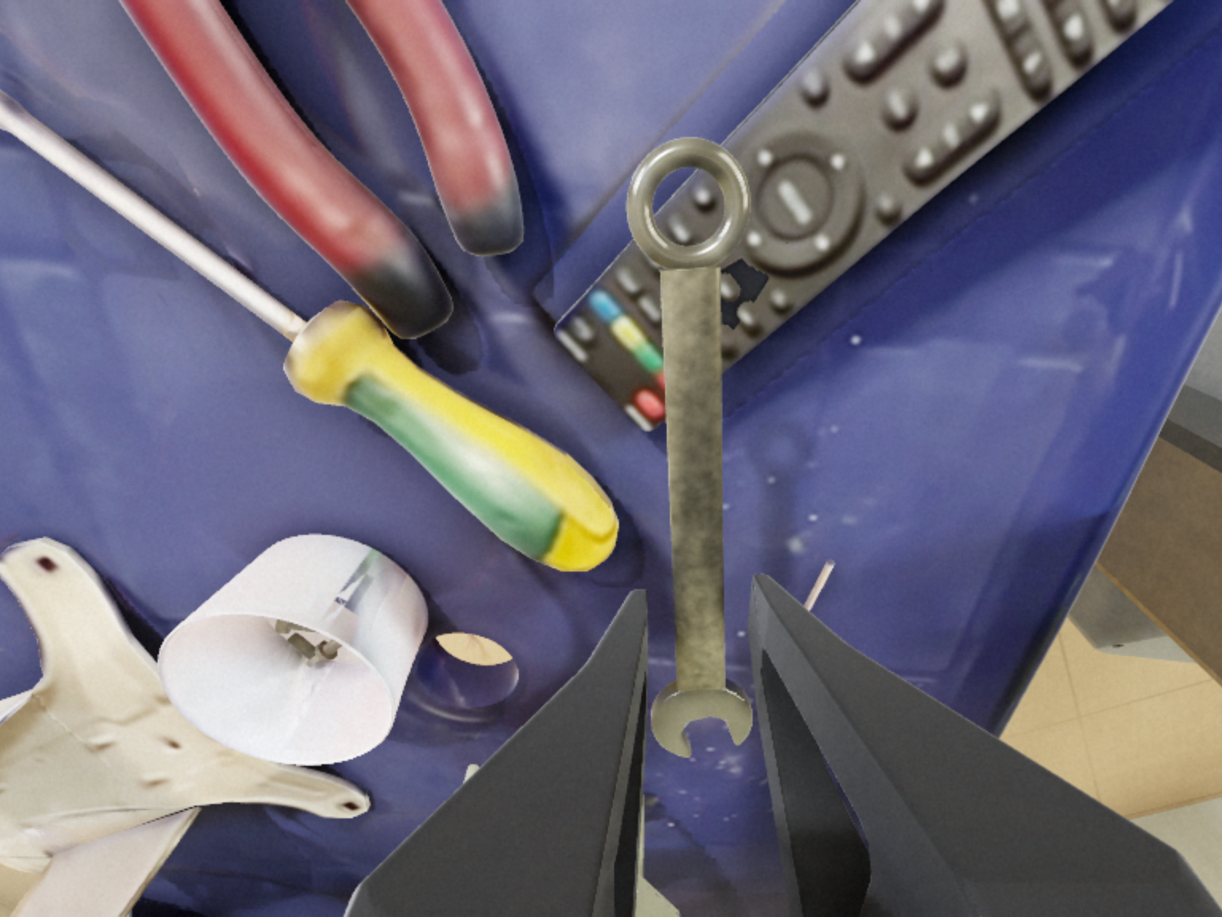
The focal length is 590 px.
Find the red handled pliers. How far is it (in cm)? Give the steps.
Position in the image: (312, 171)
Edges: (251, 187), (314, 135)
Size in the image = √((314 - 251)² + (187 - 135)²) = 82 px
True size ≈ 1.8 cm
Depth = focal length × true size / size in the image = 590 × 1.8 / 82 = 13.0 cm
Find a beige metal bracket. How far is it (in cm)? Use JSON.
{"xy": [142, 758], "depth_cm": 22.7}
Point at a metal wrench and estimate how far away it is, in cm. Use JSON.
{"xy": [699, 429], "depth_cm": 9.9}
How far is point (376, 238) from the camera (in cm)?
13.9
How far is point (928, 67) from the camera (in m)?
0.122
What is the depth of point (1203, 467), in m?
0.378
